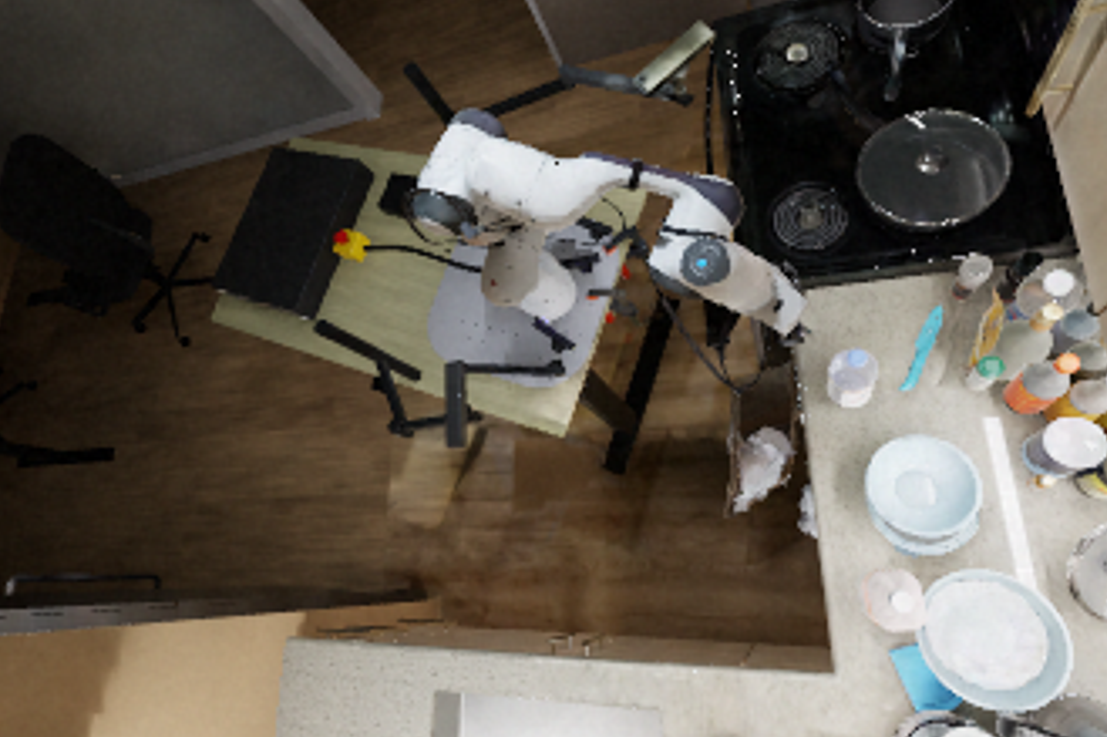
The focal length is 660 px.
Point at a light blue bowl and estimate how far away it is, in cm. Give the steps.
Position in the image: (923, 479)
Endpoints: (923, 434), (923, 535)
Size in pixels = 535 - 434 = 101 px
Real size: about 18.6 cm
Depth = focal length * real size / size in pixels = 660 * 18.6 / 101 = 121.5 cm
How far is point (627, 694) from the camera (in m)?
1.383
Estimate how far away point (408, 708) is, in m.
1.550
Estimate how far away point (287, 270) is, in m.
1.889
